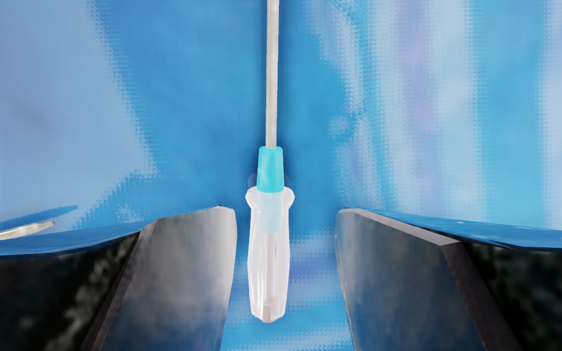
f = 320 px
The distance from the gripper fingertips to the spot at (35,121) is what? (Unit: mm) 75 mm
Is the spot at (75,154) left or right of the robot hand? left
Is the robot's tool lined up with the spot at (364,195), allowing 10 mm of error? no
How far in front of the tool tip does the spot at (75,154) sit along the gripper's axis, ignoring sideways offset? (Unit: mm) 15 mm
